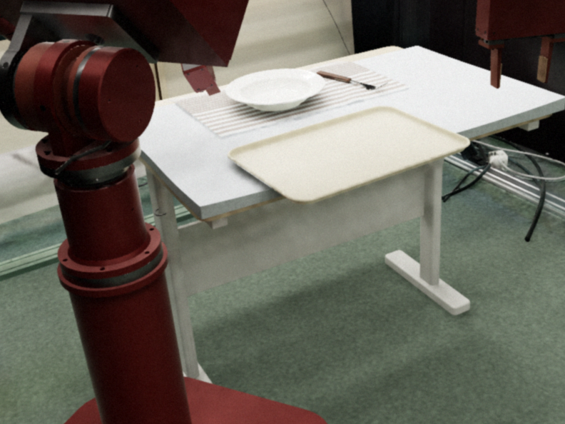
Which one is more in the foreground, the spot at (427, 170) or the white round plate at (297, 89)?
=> white round plate at (297, 89)
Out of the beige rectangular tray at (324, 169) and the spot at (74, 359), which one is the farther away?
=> spot at (74, 359)
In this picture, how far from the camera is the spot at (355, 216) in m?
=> 1.93
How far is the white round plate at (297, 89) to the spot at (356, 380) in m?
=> 0.70
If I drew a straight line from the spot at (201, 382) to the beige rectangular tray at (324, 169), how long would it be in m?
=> 0.50
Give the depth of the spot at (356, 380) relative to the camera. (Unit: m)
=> 1.83
